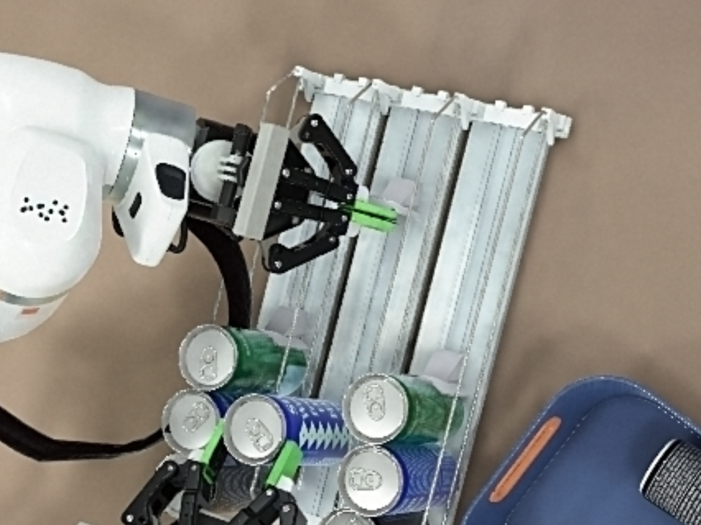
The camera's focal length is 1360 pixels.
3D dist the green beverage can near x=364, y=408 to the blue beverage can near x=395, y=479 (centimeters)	6
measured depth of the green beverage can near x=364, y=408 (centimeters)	100
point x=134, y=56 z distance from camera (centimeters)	129
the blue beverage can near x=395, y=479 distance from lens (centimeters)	99
